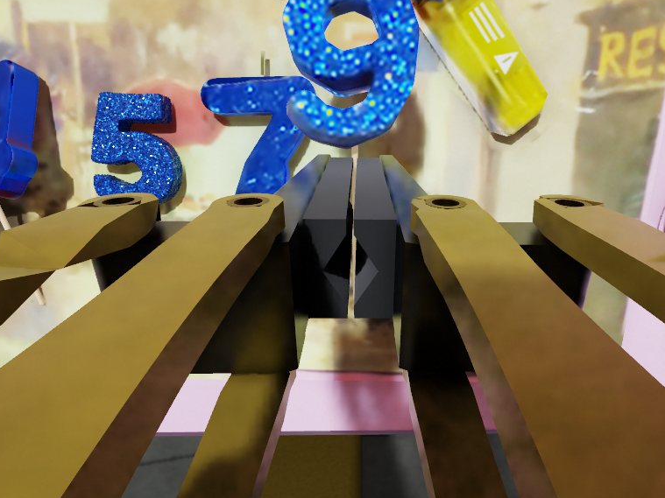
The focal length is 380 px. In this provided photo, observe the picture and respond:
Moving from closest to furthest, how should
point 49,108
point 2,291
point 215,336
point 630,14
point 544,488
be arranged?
point 544,488 < point 2,291 < point 215,336 < point 630,14 < point 49,108

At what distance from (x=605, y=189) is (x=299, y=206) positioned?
16.0cm

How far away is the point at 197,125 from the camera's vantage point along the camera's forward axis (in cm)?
17.2

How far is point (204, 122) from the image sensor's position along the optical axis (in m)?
0.17

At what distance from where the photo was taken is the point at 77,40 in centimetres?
17.0

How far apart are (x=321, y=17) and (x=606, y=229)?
10.5 cm

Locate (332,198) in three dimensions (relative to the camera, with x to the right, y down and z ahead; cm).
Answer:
(0.0, -1.0, 8.0)

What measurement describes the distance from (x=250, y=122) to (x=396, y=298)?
0.426 ft

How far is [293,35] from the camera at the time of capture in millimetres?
117

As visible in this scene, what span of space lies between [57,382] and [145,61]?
0.593 feet

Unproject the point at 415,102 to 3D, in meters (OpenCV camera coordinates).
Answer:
(0.037, -0.063, 0.163)

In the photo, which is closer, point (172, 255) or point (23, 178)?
point (172, 255)

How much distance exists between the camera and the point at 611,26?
0.496ft

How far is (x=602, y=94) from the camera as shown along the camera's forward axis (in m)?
0.16

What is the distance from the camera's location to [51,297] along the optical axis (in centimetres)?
19.1

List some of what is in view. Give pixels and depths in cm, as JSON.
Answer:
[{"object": "blue glitter number nine", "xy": [306, 28], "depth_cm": 11.7}]

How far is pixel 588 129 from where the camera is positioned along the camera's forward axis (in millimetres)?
159

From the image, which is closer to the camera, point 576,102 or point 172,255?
point 172,255
